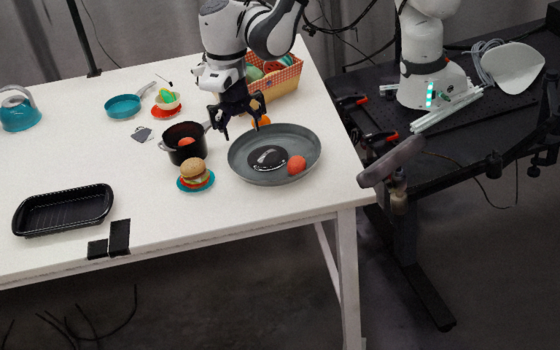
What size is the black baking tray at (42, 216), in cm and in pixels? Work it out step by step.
Real size: about 25.5 cm
Edge pixels: (11, 220), (113, 201)
Size in the image = sqrt((113 - 11)^2 + (220 - 201)^2) = 104 px
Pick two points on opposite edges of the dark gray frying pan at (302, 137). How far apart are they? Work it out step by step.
Real size: about 24.6 cm
Edge pixels: (227, 154), (320, 154)
Size in the image = 320 - 227 = 93 px
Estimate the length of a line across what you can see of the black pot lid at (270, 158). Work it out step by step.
Real size: about 11.0 cm
Edge pixels: (247, 158), (288, 158)
Size in the image = 288 - 247 = 41 px
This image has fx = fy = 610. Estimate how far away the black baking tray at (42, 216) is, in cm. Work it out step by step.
Depth = focal length * real size / size in the image = 610 * 25.5 / 104 = 149.6 cm
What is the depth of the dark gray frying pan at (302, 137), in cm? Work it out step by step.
Depth = focal length * real size / size in the image = 610 * 24.6 / 93 = 161.4 cm
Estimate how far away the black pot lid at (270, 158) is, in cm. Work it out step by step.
Depth = focal length * real size / size in the image = 610 * 11.0 / 41 = 163.7 cm
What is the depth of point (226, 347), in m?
2.100
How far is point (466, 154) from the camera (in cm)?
162.3
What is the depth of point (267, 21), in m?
1.291
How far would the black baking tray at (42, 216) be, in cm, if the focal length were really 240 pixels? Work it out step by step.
Depth = focal length * real size / size in the image = 240 * 25.5 / 104 = 58.8 cm
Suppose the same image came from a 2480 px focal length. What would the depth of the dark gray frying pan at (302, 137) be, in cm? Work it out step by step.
Depth = focal length * real size / size in the image = 2480 * 24.6 / 93 = 656.0 cm
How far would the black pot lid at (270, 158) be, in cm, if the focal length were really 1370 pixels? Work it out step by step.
Depth = focal length * real size / size in the image = 1370 * 11.0 / 41 = 367.6 cm
